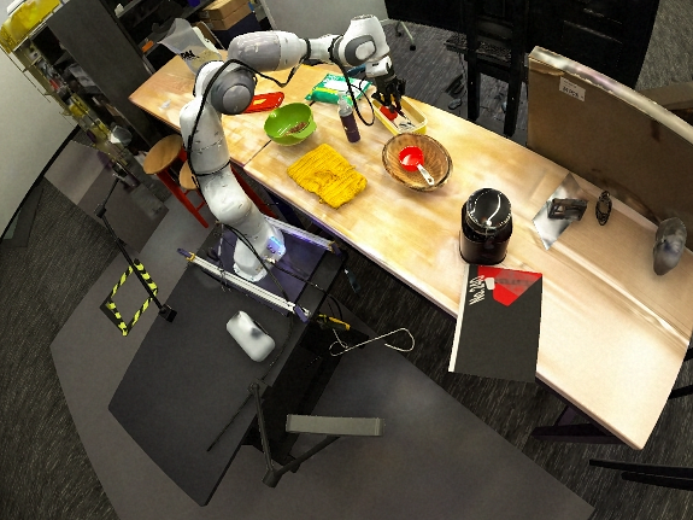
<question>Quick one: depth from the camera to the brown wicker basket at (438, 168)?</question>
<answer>99.6 cm.</answer>
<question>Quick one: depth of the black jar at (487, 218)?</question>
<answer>72.4 cm.</answer>
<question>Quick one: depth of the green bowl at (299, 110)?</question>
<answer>125.4 cm.</answer>
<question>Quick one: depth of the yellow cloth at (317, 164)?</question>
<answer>114.5 cm.</answer>
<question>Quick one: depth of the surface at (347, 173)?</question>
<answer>108.2 cm.</answer>
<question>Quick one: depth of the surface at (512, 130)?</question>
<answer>189.5 cm.</answer>
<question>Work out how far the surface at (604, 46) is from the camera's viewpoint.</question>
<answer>107.1 cm.</answer>
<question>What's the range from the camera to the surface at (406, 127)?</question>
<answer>109.2 cm.</answer>
